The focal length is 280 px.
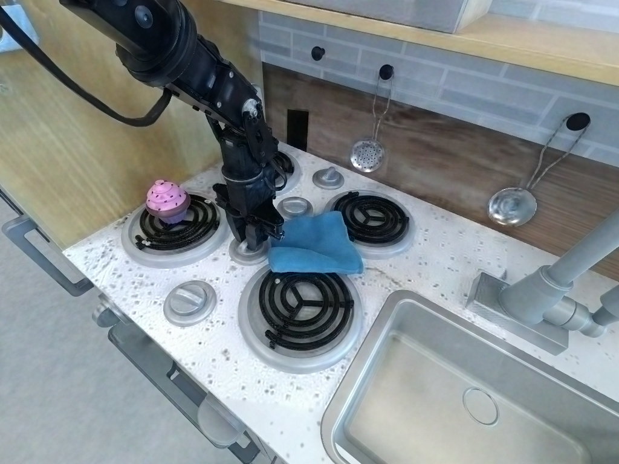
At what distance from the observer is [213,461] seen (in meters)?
0.674

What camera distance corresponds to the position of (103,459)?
0.665 metres

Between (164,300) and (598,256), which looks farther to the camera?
(164,300)

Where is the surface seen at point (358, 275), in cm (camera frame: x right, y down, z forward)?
(6.1, 5.3, 34.0)

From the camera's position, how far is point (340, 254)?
0.332 m

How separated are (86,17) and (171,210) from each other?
0.736ft

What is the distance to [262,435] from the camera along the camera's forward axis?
0.743 feet

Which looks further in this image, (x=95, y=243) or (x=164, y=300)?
(x=95, y=243)

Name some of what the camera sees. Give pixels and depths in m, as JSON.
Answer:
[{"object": "metal ladle", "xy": [511, 211], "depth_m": 0.368}, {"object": "tap spout", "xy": [593, 249], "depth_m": 0.224}, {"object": "hanging metal strainer spoon", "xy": [356, 144], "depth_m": 0.436}, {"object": "stove knob", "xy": [242, 250], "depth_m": 0.337}, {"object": "pink cupcake", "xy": [167, 205], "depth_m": 0.327}, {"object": "panel knob", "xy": [210, 425], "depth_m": 0.273}]

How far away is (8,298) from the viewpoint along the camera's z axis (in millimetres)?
929

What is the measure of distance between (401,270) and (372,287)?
0.158ft

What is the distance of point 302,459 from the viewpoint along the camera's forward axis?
0.714 ft

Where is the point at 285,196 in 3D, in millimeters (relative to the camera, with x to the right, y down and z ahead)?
(-38, -56, 435)

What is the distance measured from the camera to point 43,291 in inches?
37.51

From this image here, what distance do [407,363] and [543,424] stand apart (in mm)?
148

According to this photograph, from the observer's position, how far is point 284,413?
0.238 m

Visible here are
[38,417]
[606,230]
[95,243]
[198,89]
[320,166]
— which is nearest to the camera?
[198,89]

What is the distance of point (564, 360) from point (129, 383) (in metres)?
0.959
